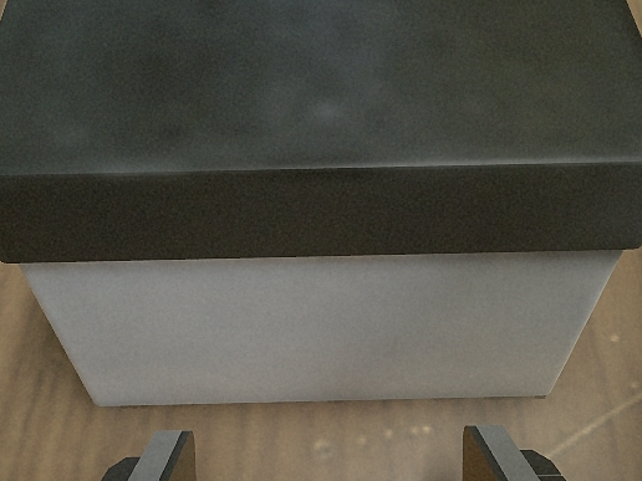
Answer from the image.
Hey, which is nearer the camera, the point at column 451, row 440 or the point at column 475, row 143?
(a) the point at column 451, row 440
(b) the point at column 475, row 143
-> (b) the point at column 475, row 143
From the camera, how far is the point at column 479, row 252?
(a) 22 millimeters
(b) 40 millimeters
(c) 74 millimeters
(d) 136 millimeters
-> (d) 136 millimeters
Out of the point at column 281, row 464 and the point at column 309, row 73, which is closer in?
(a) the point at column 281, row 464
(b) the point at column 309, row 73
-> (b) the point at column 309, row 73
How far is the point at column 284, row 444 from me, looking through this camera?
(a) 181 millimeters
(b) 84 millimeters
(c) 39 millimeters
(d) 390 millimeters
-> (a) 181 millimeters
I want to know how far the point at column 217, row 13 is from the camera.
(a) 140 millimeters
(b) 77 millimeters
-> (a) 140 millimeters
